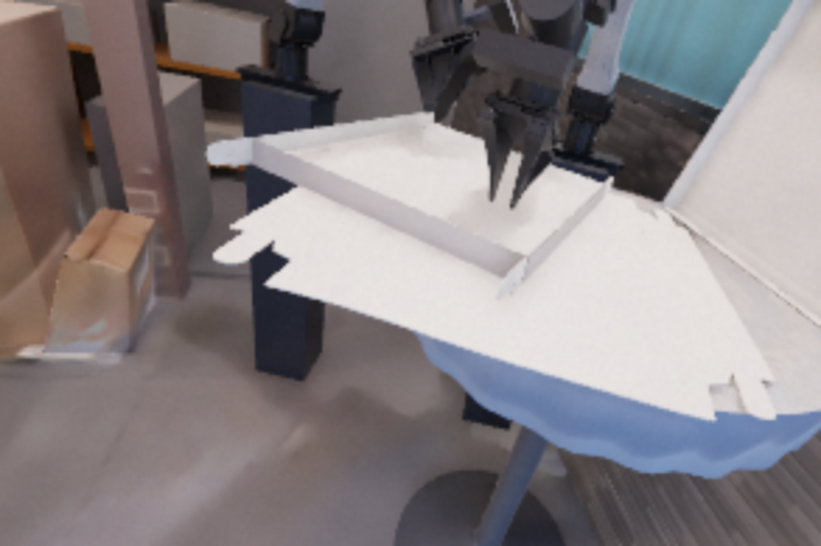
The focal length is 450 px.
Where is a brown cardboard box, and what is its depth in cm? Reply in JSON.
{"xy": [93, 284], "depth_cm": 108.0}
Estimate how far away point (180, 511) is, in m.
0.940
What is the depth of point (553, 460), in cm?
125.4
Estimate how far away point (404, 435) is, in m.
1.218
